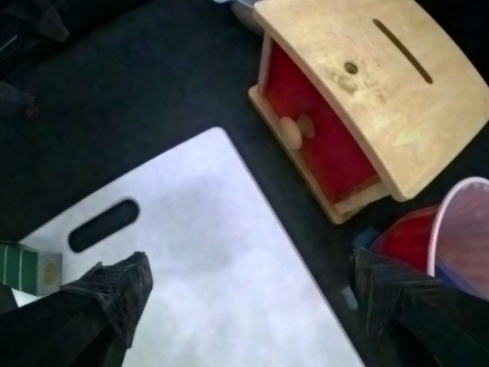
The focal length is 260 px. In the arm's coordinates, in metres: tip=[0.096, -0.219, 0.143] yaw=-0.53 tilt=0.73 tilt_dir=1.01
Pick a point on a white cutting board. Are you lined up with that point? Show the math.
White cutting board: pixel (224, 345)
Where the gripper would land if it went straight down: (241, 252)
Error right in the image ≈ -0.013 m
Error up in the image ≈ -0.078 m
Image right, in the arm's axes = (cos(yaw), sin(yaw)) = (cos(-0.53), sin(-0.53)) = (0.863, -0.506)
Image up, in the arm's axes = (-sin(yaw), cos(yaw)) = (0.506, 0.863)
Move = error right × image right + error up × image up = -0.013 × (0.863, -0.506) + (-0.078) × (0.506, 0.863) = (-0.051, -0.061) m
Target = tip + move = (0.096, -0.219) + (-0.051, -0.061) = (0.045, -0.280) m
Length of the move = √((-0.051)² + (-0.061)²) = 0.080 m
Lined up (within 0.02 m)? 0.080 ≥ 0.02, so no
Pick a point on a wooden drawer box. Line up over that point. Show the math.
Wooden drawer box: pixel (332, 74)
Where the gripper would land if it went straight down: (241, 252)
Error right in the image ≈ 0.046 m
Error up in the image ≈ 0.092 m
Image right, in the arm's axes = (cos(yaw), sin(yaw)) = (cos(-0.53), sin(-0.53)) = (0.863, -0.506)
Image up, in the arm's axes = (-sin(yaw), cos(yaw)) = (0.506, 0.863)
Move = error right × image right + error up × image up = 0.046 × (0.863, -0.506) + 0.092 × (0.506, 0.863) = (0.086, 0.056) m
Target = tip + move = (0.096, -0.219) + (0.086, 0.056) = (0.182, -0.163) m
Length of the move = √(0.086² + 0.056²) = 0.103 m
Lined up to begin with (within 0.02 m)? 0.103 ≥ 0.02, so no
